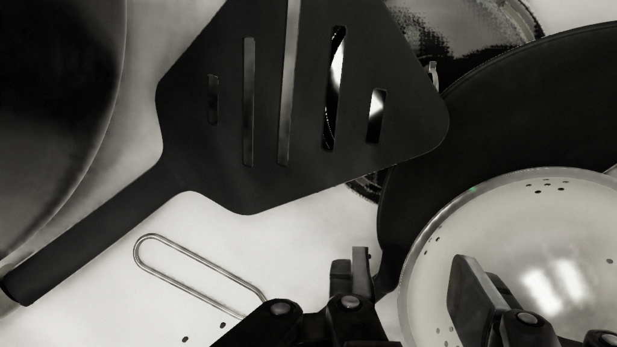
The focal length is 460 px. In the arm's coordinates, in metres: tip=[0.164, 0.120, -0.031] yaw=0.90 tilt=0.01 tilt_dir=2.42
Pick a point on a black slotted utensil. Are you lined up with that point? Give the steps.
Black slotted utensil: at (184, 132)
Spot straight below the gripper: (400, 254)
Error right in the image ≈ -0.094 m
Error up in the image ≈ 0.039 m
Image right, in the arm's axes = (cos(yaw), sin(yaw)) = (cos(0.90), sin(0.90)) = (0.622, 0.783)
Image up, in the arm's axes = (-sin(yaw), cos(yaw)) = (-0.783, 0.622)
Move = error right * image right + error up * image up = -0.094 * (0.622, 0.783) + 0.039 * (-0.783, 0.622) = (-0.089, -0.049) m
Target = tip + move = (0.164, 0.120) + (-0.089, -0.049) = (0.075, 0.071) m
Distance to move = sqrt((-0.089)^2 + (-0.049)^2) = 0.102 m
Lined up (within 0.02 m)? 0.102 >= 0.02, so no
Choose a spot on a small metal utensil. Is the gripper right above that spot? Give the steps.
Small metal utensil: at (190, 291)
Spot straight below the gripper: (400, 254)
Error right in the image ≈ -0.092 m
Error up in the image ≈ -0.036 m
Image right, in the arm's axes = (cos(yaw), sin(yaw)) = (cos(0.90), sin(0.90)) = (0.622, 0.783)
Image up, in the arm's axes = (-sin(yaw), cos(yaw)) = (-0.783, 0.622)
Move = error right * image right + error up * image up = -0.092 * (0.622, 0.783) + (-0.036) * (-0.783, 0.622) = (-0.029, -0.094) m
Target = tip + move = (0.164, 0.120) + (-0.029, -0.094) = (0.135, 0.026) m
Distance to move = sqrt((-0.029)^2 + (-0.094)^2) = 0.098 m
Lined up (within 0.02 m)? 0.098 >= 0.02, so no
